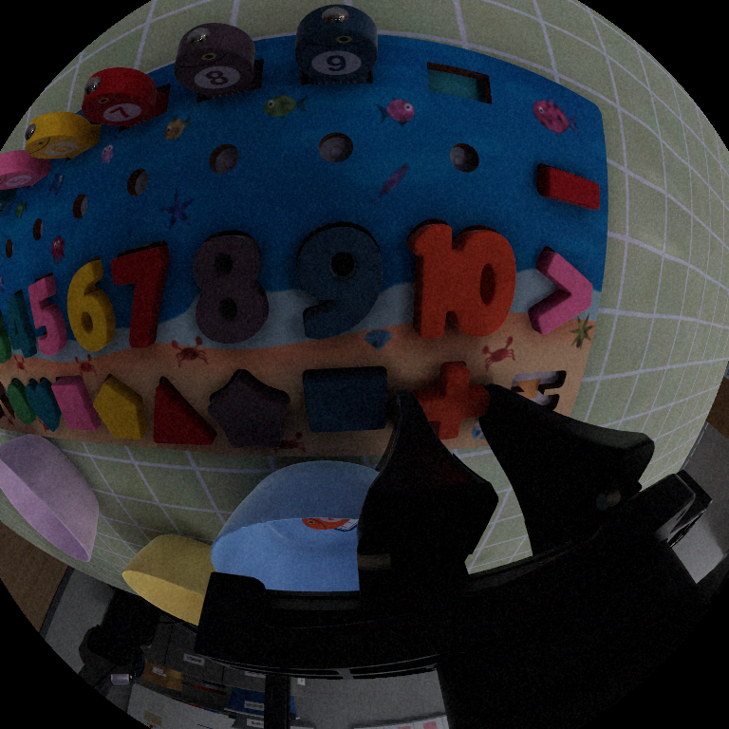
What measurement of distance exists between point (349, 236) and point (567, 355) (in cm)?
11.2

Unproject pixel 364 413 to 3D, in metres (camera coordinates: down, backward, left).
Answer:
(0.019, -0.111, 0.000)

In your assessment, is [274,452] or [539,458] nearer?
[539,458]

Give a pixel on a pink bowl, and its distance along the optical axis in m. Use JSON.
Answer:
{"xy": [66, 495], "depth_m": 0.109}

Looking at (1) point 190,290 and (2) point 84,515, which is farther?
(2) point 84,515

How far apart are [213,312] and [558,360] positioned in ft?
0.48

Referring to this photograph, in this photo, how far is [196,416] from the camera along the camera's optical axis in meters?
0.11

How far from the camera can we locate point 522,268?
0.10 metres

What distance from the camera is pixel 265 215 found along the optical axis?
8.4cm

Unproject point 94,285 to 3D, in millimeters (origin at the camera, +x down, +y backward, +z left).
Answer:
(-34, -83, 116)

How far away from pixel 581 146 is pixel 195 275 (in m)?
0.16

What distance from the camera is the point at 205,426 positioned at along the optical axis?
11.4 cm

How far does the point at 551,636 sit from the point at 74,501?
0.25 m

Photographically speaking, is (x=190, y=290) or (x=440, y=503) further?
(x=190, y=290)

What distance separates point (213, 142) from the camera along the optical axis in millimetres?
70

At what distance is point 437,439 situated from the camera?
0.237ft

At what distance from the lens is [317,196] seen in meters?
0.08

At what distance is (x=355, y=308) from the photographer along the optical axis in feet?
0.31
